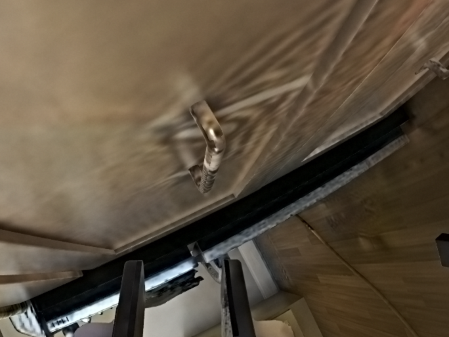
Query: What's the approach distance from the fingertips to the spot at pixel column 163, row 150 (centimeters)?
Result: 7 cm along the approach axis.
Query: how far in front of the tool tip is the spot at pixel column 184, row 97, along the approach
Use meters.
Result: Roughly 0.03 m.
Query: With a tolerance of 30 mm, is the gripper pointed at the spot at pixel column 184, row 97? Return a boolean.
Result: False
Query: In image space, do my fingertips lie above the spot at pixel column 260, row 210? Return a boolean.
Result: False.
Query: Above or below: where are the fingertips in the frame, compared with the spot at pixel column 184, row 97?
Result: In the frame, the fingertips are below the spot at pixel column 184, row 97.
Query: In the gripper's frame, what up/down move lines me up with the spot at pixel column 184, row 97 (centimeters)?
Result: Move the gripper 6 cm up.
